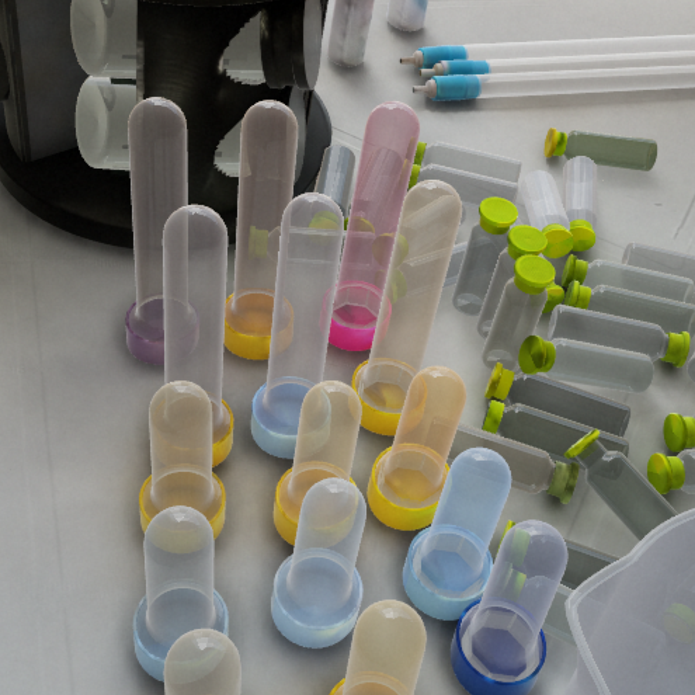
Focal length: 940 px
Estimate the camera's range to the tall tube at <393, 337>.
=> Approx. 37.0cm.
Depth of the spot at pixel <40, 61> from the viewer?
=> Approx. 43.4cm.
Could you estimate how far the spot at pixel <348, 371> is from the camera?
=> Approx. 43.2cm.
